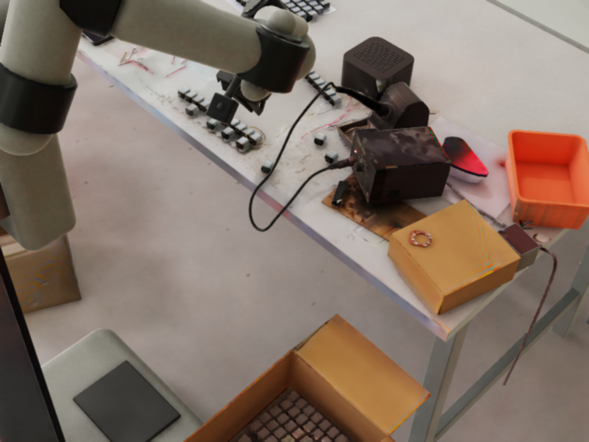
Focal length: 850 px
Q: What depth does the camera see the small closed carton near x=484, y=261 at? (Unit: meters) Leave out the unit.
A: 1.37
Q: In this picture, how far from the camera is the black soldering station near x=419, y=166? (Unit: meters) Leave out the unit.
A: 1.47
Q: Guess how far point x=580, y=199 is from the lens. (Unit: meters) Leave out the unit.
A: 1.52
